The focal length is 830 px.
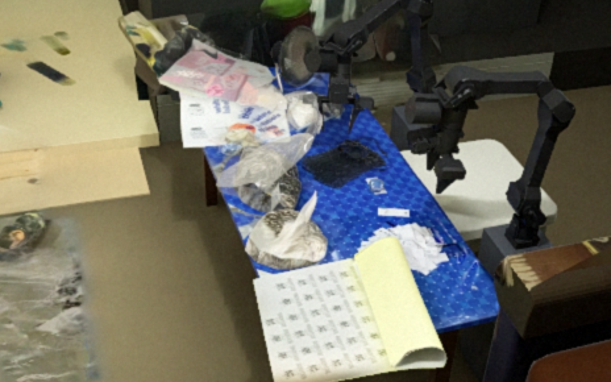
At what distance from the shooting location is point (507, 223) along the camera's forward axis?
2.145 meters

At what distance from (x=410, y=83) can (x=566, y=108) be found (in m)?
0.717

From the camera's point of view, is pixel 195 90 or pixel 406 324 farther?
pixel 195 90

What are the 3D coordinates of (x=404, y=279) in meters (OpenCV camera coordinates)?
(0.219, 0.196, 1.827)

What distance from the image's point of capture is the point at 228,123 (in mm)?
2417

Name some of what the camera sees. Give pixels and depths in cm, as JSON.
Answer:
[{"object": "pink printed film", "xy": [183, 77], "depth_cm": 250.0}, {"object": "rolled sticker sheet", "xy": [336, 302], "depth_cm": 184.1}]

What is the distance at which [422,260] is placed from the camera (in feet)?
6.409

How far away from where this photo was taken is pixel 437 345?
1687 mm

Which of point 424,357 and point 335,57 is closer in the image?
point 424,357

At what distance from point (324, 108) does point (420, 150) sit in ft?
2.426

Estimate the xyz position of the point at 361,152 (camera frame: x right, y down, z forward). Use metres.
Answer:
(0.154, -0.107, 2.285)

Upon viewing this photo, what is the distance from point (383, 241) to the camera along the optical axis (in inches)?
75.53

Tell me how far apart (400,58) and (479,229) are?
137.3 centimetres

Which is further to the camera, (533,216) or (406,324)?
(533,216)

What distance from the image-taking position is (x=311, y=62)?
210.7 cm

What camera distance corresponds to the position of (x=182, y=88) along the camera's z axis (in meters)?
2.461

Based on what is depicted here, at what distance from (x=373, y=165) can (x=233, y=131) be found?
0.408 metres

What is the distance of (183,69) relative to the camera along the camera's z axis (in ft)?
8.314
